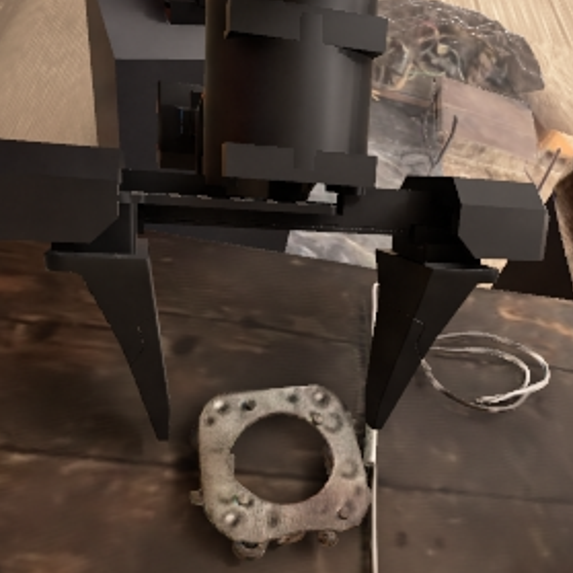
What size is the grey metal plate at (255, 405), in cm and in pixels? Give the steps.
Actual span ≈ 6.2 cm
Opposite edges: (199, 482), (361, 457)
Span in the image = sqrt((361 - 199)^2 + (482 - 457)^2) = 164 px
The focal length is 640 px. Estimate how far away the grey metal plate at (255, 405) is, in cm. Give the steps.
Depth = focal length * actual span / span in the image = 640 * 6.2 / 164 = 24.2 cm
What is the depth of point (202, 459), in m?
0.234
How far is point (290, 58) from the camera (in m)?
0.192
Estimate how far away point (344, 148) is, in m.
0.206
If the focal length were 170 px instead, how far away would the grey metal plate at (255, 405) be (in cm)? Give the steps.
Depth = focal length * actual span / span in the image = 170 * 6.2 / 164 = 6.4 cm
